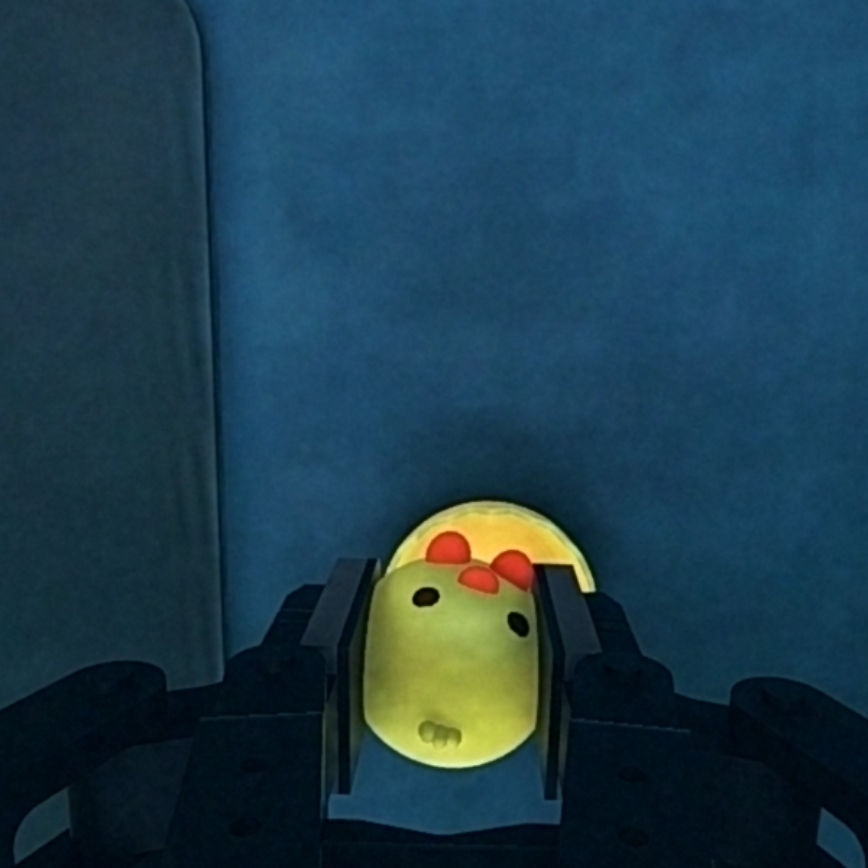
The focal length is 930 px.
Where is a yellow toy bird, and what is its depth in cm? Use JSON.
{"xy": [469, 618], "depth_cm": 13.8}
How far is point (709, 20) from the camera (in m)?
0.184
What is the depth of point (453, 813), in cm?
23.3
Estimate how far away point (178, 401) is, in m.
0.200
